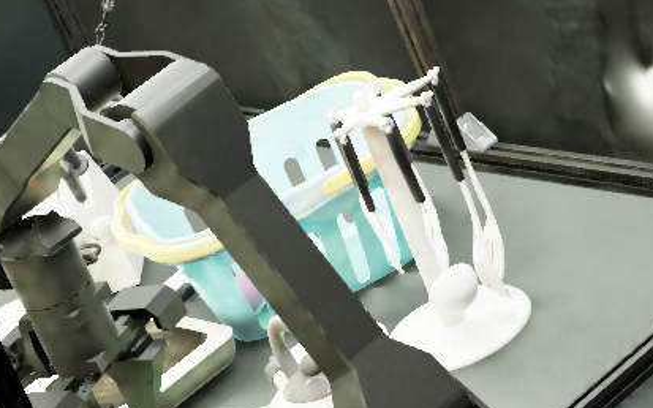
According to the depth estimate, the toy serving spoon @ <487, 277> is 200 centimetres from the camera.
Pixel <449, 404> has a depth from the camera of 169 centimetres.
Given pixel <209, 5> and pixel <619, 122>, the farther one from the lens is pixel <209, 5>.
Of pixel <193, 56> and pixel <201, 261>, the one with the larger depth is pixel <193, 56>.
